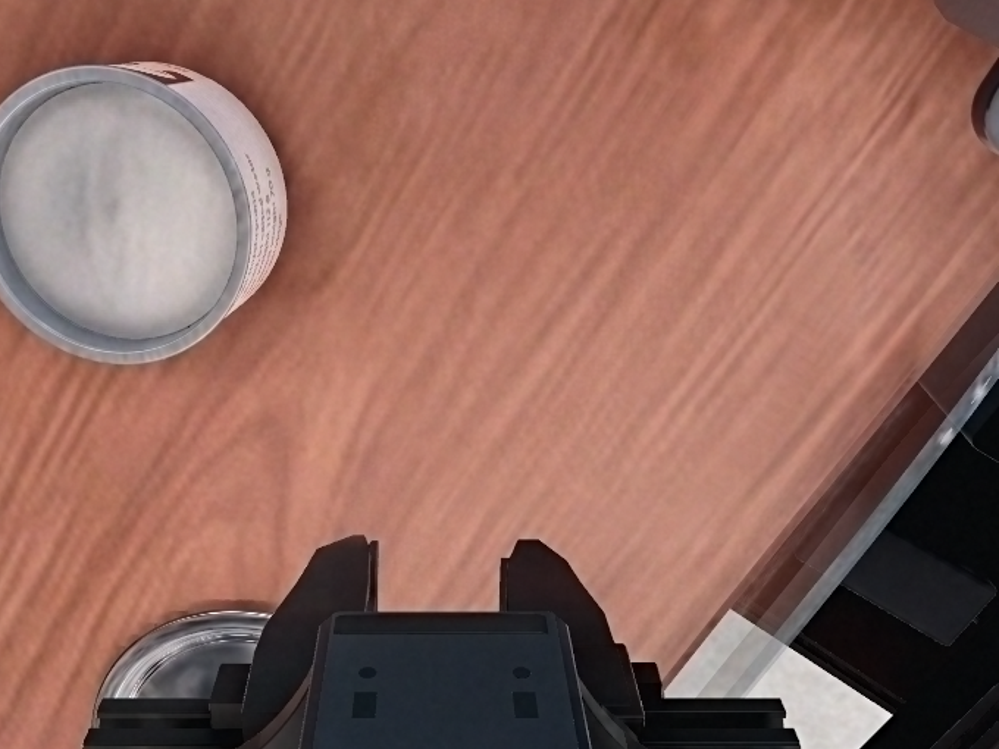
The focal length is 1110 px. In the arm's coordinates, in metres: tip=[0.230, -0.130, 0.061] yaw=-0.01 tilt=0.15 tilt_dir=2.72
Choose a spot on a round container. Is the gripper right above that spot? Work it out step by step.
Round container: pixel (59, 223)
Spot straight below the gripper: (485, 417)
Gap right in the picture ≈ -0.098 m
Gap up in the picture ≈ 0.051 m
Picture right, in the arm's axes = (cos(yaw), sin(yaw)) = (cos(-0.01), sin(-0.01)) = (1.000, -0.010)
Picture up, in the arm's axes = (-sin(yaw), cos(yaw)) = (0.010, 1.000)
Move = gap right × picture right + gap up × picture up = -0.098 × (1.000, -0.010) + 0.051 × (0.010, 1.000) = (-0.097, 0.052) m
New position = tip + move = (0.230, -0.130) + (-0.097, 0.052) = (0.133, -0.078) m
Distance to move = √((-0.097)² + 0.052²) = 0.110 m
Lined up (within 0.02 m)? 0.110 ≥ 0.02, so no
